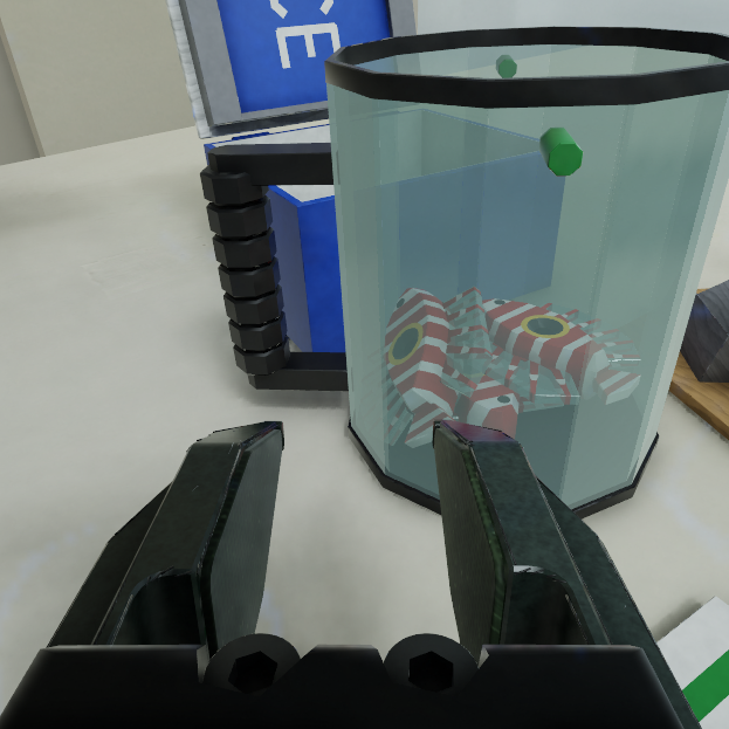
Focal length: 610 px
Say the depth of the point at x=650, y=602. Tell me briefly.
Approximately 15.6 cm.
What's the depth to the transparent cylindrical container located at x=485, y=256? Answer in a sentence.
It's 13.4 cm away.
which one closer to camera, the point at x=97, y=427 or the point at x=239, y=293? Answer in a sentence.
The point at x=239, y=293 is the nearer one.
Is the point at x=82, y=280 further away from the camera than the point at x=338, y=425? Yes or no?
Yes.
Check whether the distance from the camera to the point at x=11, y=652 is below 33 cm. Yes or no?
Yes.
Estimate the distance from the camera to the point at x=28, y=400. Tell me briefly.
24.4 cm or so.
